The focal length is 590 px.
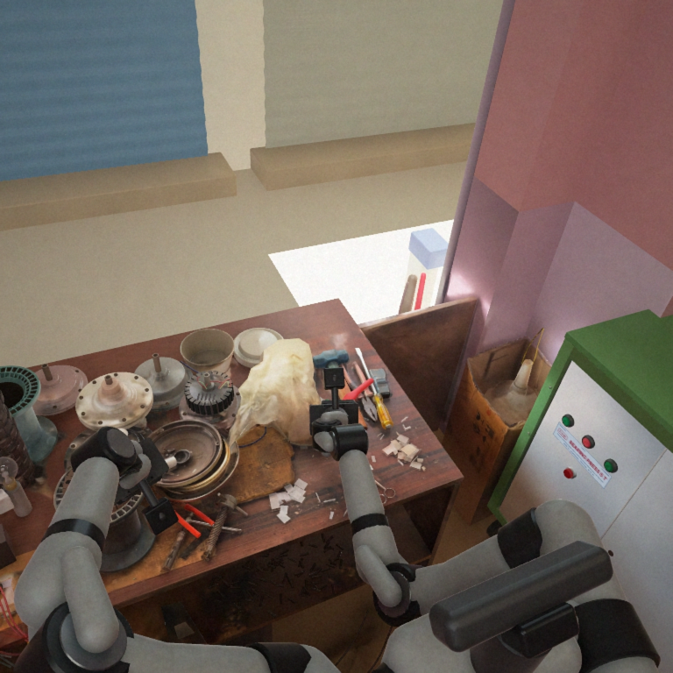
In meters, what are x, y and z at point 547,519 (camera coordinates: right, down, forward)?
(0.269, 0.234, 0.753)

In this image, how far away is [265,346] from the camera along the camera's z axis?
1623 mm

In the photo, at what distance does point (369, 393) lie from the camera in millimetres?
1547

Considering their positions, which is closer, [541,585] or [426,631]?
[541,585]

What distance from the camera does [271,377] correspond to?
4.622 feet

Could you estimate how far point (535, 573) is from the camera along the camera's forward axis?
0.523 metres

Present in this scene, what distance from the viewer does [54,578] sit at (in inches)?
21.93

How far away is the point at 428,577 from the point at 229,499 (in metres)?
0.538

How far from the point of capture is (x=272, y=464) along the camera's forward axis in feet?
4.491

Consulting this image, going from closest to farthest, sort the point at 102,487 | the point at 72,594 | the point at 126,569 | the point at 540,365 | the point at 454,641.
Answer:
the point at 454,641, the point at 72,594, the point at 102,487, the point at 126,569, the point at 540,365

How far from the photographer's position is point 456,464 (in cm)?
214.2

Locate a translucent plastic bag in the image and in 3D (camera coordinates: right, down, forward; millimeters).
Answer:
(276,379), at (-144, 102, 1409)

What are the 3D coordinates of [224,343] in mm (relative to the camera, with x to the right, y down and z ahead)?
(-308, 21, 1623)

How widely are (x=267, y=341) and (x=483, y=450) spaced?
83.3 centimetres

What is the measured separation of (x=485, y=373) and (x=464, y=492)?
0.439 meters

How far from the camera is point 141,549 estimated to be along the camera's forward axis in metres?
1.186

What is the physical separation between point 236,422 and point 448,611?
2.947 ft

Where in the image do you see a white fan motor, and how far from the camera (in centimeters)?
[102,398], 133.7 centimeters

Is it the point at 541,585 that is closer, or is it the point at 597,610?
the point at 541,585
